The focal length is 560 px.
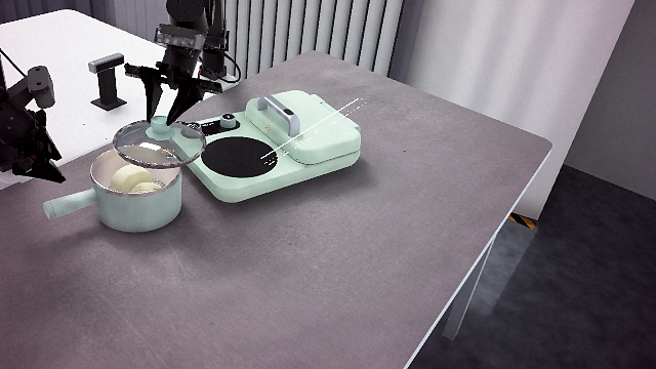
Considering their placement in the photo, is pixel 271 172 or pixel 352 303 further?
pixel 271 172

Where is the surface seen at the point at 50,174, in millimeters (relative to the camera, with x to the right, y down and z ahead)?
(-435, -15, 886)

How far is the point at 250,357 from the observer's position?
0.824m

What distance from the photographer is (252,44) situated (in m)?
2.698

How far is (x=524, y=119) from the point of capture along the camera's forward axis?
230.9 cm

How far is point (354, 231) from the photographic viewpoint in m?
1.092

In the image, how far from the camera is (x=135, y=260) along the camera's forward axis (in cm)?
95.0

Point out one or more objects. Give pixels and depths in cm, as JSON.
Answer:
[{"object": "clear pot lid", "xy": [158, 147], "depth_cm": 94.7}]

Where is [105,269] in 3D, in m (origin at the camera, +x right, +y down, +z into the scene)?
(-0.365, 0.139, 0.926)

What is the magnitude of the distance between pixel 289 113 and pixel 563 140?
1.488 m

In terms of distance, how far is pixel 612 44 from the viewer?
201.2 cm

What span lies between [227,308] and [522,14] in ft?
5.720

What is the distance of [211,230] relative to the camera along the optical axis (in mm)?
1039

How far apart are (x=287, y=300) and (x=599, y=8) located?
1.666 metres

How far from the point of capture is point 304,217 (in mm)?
1105

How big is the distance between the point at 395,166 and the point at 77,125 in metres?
0.723

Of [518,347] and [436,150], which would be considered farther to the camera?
[518,347]

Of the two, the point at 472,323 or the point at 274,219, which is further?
the point at 472,323
